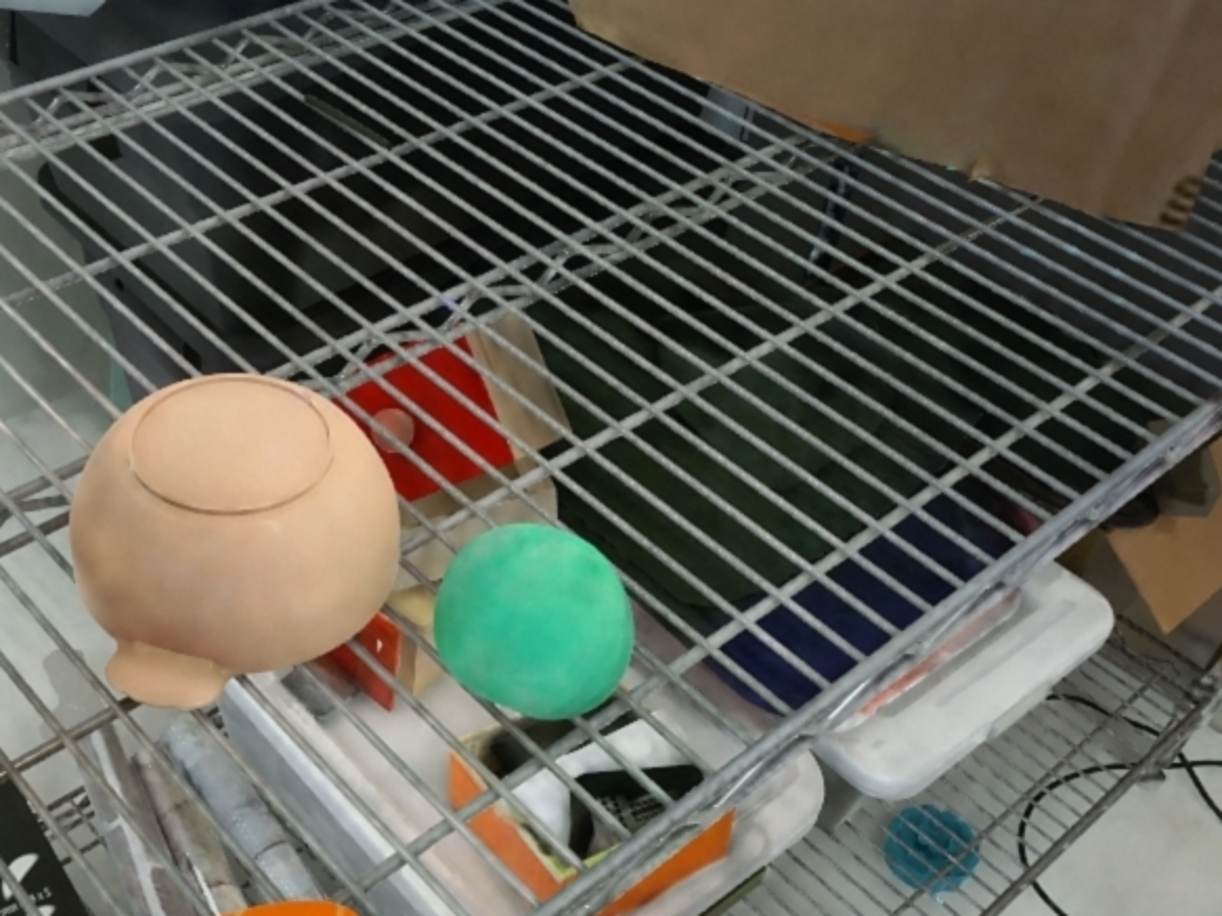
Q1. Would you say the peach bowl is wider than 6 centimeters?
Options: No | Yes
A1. Yes

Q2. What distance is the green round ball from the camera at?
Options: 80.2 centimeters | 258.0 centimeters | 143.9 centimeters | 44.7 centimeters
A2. 44.7 centimeters

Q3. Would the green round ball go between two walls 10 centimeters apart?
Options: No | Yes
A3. Yes

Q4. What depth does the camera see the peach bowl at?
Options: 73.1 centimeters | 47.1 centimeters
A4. 47.1 centimeters

